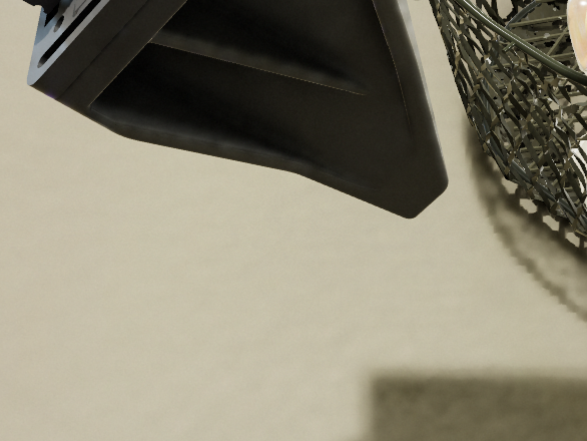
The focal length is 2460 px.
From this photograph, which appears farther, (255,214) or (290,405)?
(255,214)

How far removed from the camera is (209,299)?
25.85 inches

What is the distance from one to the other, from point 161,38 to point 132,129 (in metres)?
0.023

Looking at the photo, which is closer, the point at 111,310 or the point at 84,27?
the point at 84,27

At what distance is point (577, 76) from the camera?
1.840 feet

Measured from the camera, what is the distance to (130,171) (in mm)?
692

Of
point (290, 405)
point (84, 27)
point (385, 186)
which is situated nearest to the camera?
point (84, 27)

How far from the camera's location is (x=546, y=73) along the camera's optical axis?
703 millimetres

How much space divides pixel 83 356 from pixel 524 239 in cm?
12.3

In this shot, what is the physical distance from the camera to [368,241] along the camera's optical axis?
0.667 m

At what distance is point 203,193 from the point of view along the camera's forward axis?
0.684 meters

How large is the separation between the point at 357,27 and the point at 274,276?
0.229 metres

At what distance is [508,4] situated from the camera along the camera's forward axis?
0.728m

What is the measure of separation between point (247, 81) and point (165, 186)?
0.241 metres

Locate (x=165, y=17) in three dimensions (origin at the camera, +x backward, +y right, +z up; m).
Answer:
(-0.414, -0.021, 0.034)

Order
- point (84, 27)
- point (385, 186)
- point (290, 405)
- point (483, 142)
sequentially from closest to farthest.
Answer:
point (84, 27), point (385, 186), point (290, 405), point (483, 142)

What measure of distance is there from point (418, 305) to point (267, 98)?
207mm

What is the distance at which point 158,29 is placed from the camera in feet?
1.365

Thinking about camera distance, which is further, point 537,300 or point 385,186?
point 537,300

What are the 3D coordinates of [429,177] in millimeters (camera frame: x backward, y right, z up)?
(-466, 26, 8)

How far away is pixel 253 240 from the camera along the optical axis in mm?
670

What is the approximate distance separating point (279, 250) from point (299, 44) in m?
0.230

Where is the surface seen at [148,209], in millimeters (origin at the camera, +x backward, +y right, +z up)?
(-681, -40, 3)
